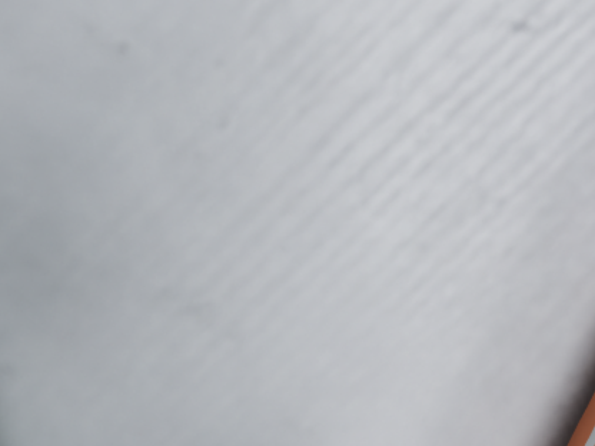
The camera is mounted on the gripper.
Along the camera's viewing axis, the spot at pixel x=378, y=363 is 19.1 centimeters out.
From the lens, the spot at pixel x=2, y=345 is about 18.6 centimeters away.
The actual distance between the spot at pixel x=220, y=296 and the spot at pixel x=245, y=269 is close to 0.6 centimeters.
The distance between the lens and the spot at pixel x=206, y=43 is 17.4 centimeters.
In this image, the depth of the spot at pixel x=220, y=296 is roughly 18.6 centimeters.
In this image, the depth of the spot at pixel x=245, y=269 is roughly 18.5 centimeters.
The estimated depth of the spot at pixel x=456, y=60 from the camera is 17.7 centimeters.
The image puts the spot at pixel x=183, y=380 at a depth of 19.0 centimeters.
